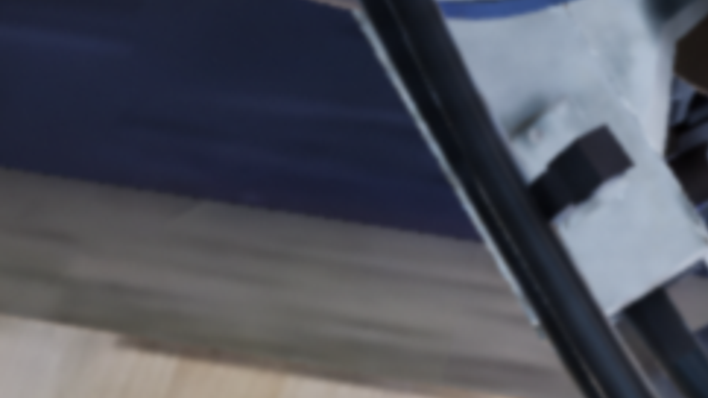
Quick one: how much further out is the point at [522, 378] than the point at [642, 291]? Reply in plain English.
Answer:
Looks like 3.5 ft.
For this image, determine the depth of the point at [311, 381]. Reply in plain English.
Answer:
Approximately 2.0 ft.
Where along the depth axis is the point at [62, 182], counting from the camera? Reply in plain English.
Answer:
Somewhere near 5.2 ft.
